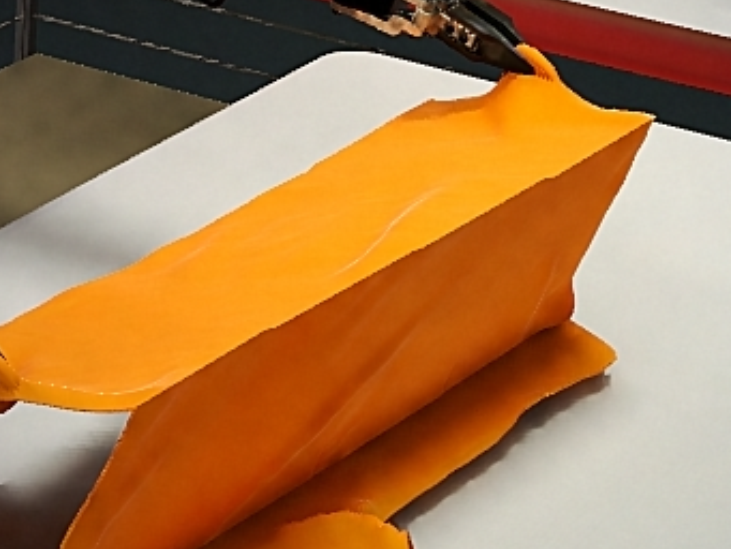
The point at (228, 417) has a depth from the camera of 2.2 metres.
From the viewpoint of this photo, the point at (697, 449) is 2.5 metres away.
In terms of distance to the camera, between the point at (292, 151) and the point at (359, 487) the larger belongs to the point at (292, 151).
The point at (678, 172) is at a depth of 2.9 metres.
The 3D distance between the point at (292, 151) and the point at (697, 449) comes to 0.5 metres.
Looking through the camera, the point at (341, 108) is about 2.9 metres away.
